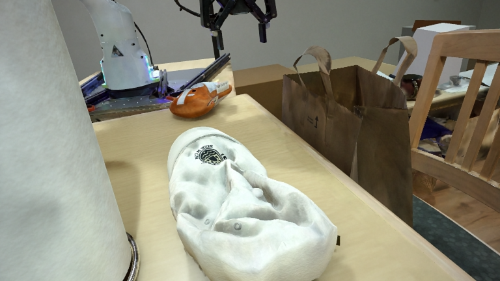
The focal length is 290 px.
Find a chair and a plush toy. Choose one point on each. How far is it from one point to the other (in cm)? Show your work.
Chair: pixel (436, 168), depth ≈ 77.3 cm
Plush toy: pixel (200, 92), depth ≈ 61.6 cm
Offset across the image ≈ 62.5 cm
Depth offset = 77.3 - 61.6 = 15.7 cm
Total distance = √(offset across the image² + depth offset²) = √(62.5² + 15.7²) = 64.4 cm
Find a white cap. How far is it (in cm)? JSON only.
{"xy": [256, 240], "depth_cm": 21.7}
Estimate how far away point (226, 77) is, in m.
1.12
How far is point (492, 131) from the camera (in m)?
1.67
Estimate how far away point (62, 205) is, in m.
0.19
